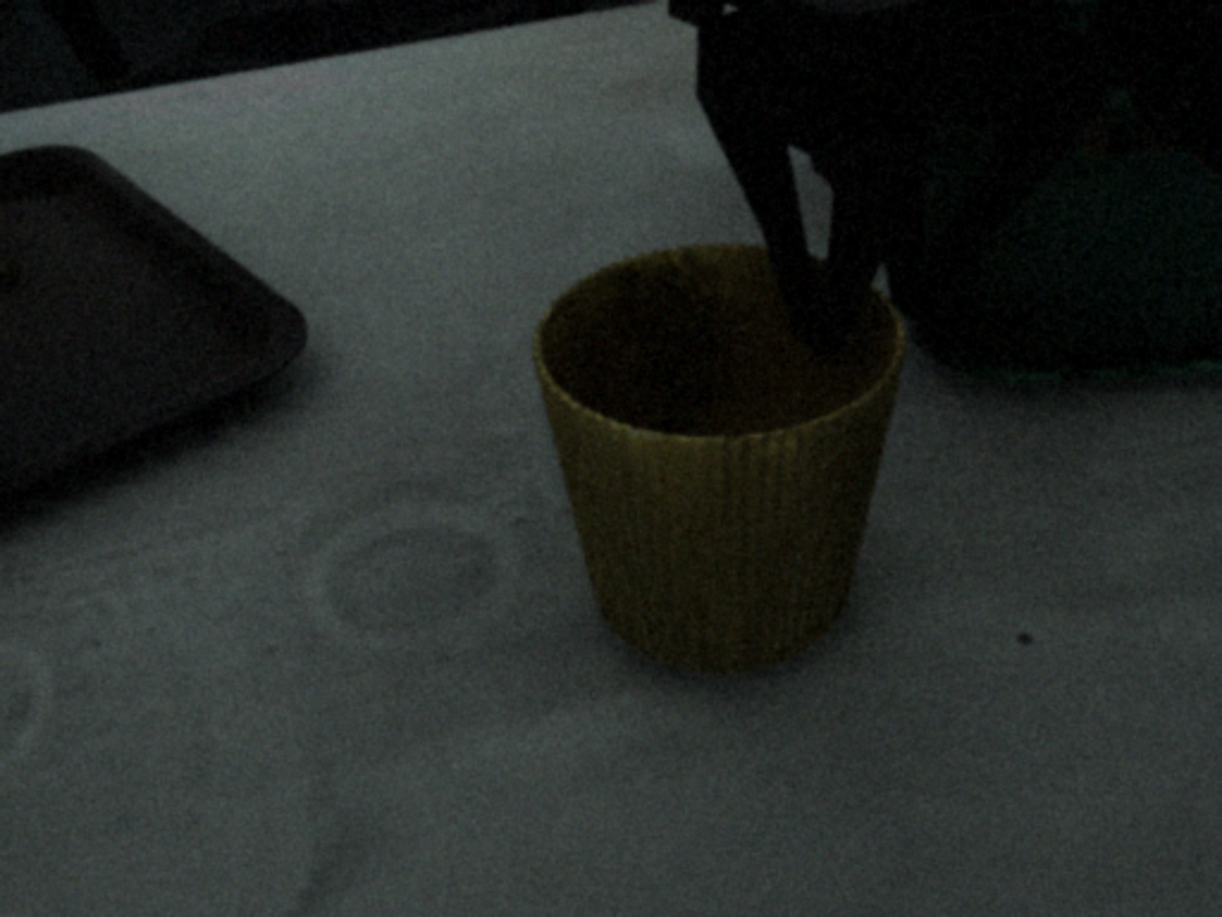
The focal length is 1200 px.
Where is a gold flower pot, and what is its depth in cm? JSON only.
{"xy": [700, 399], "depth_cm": 37.8}
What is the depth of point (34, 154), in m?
0.634
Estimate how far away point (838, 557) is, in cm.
32.3
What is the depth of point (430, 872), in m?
0.300
